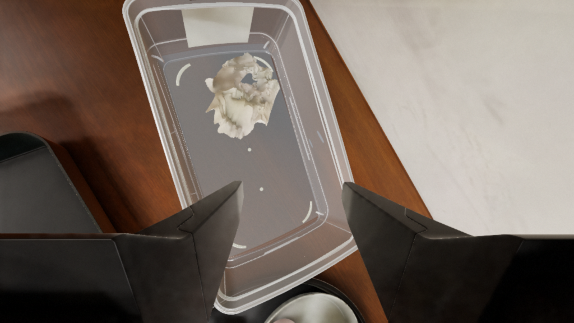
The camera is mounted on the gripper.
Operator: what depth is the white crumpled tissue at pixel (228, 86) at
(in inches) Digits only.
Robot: 10.8
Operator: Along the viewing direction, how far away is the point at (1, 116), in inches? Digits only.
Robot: 9.1
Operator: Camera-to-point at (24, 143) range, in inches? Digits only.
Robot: 8.7
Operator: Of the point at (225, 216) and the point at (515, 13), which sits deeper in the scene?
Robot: point at (515, 13)
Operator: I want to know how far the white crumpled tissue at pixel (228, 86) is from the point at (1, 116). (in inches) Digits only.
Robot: 9.7
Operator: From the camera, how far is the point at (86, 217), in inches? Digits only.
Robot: 9.8
